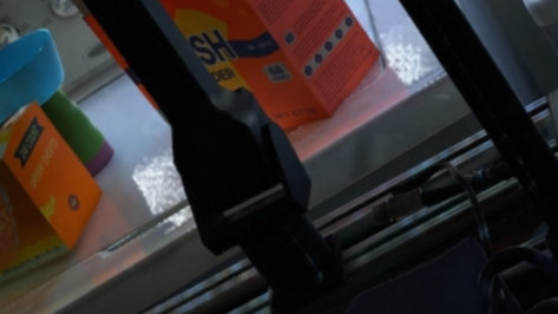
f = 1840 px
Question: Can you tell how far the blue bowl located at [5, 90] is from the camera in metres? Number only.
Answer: 1.9

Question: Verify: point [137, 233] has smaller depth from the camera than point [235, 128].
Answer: No.

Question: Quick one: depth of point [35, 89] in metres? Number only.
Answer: 1.9

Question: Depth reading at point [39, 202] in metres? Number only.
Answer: 1.8

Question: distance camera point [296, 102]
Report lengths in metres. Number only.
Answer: 1.8

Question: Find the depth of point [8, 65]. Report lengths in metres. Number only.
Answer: 2.0

